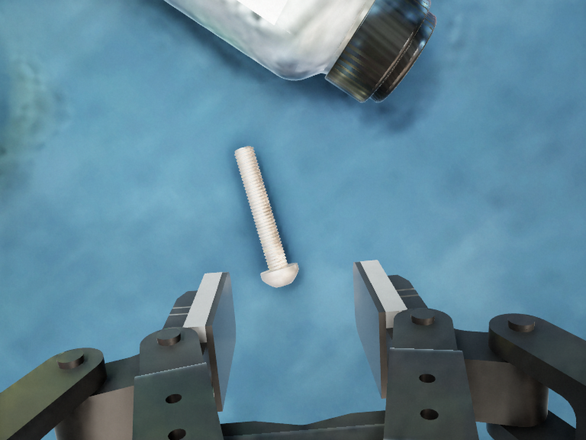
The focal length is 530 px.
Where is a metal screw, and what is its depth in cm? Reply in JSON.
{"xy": [257, 202], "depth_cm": 20.1}
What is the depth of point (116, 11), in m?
0.20
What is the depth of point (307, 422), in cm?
21.9
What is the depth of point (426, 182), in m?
0.22
